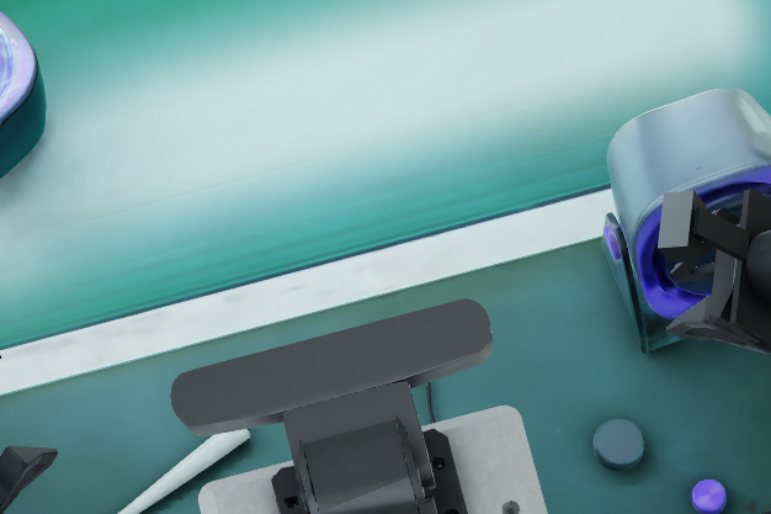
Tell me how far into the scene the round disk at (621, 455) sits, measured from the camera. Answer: ~258 cm
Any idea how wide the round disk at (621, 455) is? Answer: ~4 cm
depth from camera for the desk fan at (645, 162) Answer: ~251 cm
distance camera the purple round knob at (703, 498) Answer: ~257 cm
